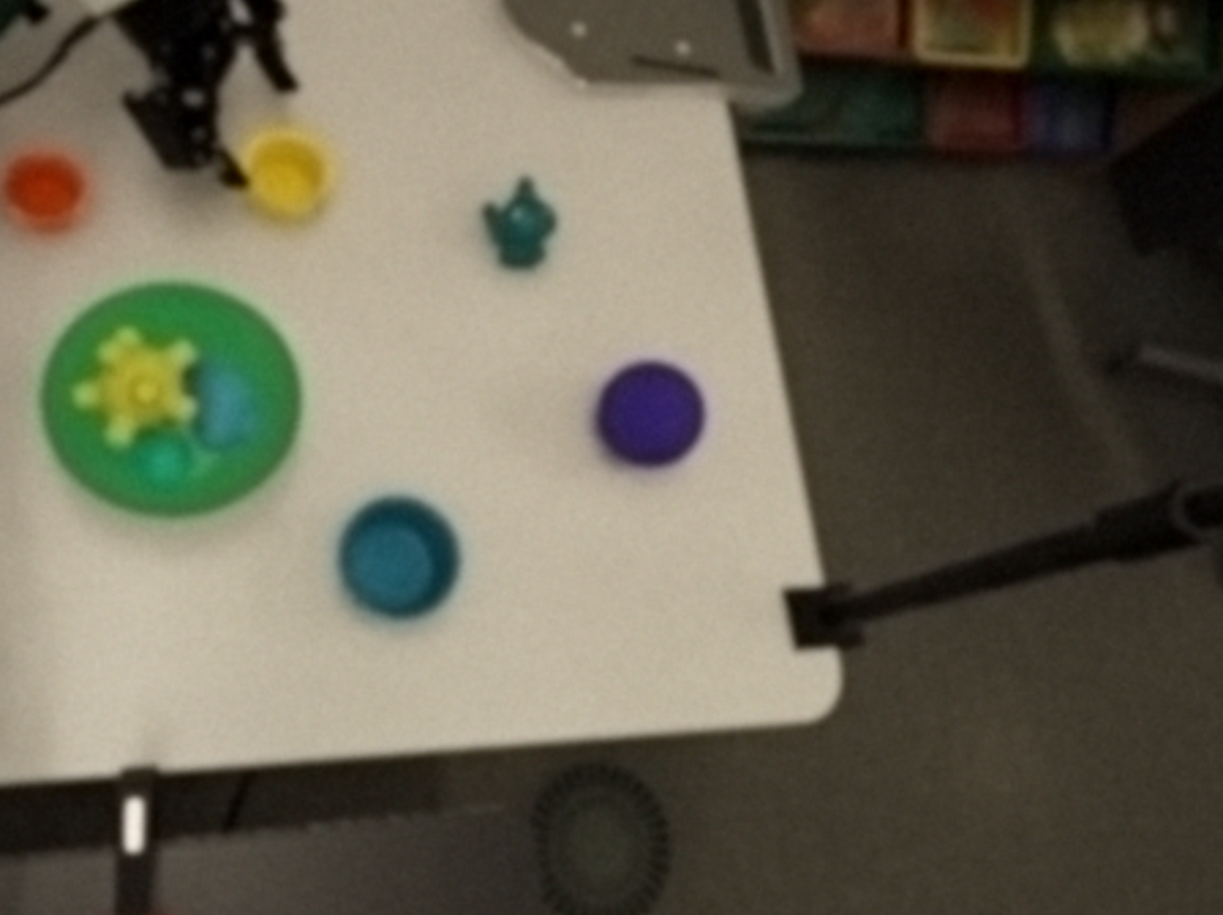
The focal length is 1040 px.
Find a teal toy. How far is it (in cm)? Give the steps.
Position in the image: (516, 251)
Opposite edges: (496, 244), (549, 206)
Apparent size = √((549 - 496)² + (244 - 206)²) = 65 px
Actual size ≈ 5.1 cm
Depth = focal length × actual size / apparent size = 1040 × 5.1 / 65 = 81.6 cm
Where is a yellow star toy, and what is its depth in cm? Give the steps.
Position in the image: (143, 385)
Opposite edges: (76, 388), (182, 388)
Apparent size = 182 - 76 = 106 px
Actual size ≈ 6.5 cm
Depth = focal length × actual size / apparent size = 1040 × 6.5 / 106 = 63.8 cm
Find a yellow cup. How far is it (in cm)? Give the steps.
Position in the image: (281, 167)
Opposite edges: (287, 130), (287, 222)
Apparent size = 222 - 130 = 92 px
Actual size ≈ 6.8 cm
Depth = focal length × actual size / apparent size = 1040 × 6.8 / 92 = 76.9 cm
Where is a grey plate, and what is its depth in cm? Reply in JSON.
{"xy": [717, 28], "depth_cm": 95.9}
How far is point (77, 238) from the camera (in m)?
0.735
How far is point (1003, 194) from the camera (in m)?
1.955
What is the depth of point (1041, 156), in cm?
202.4
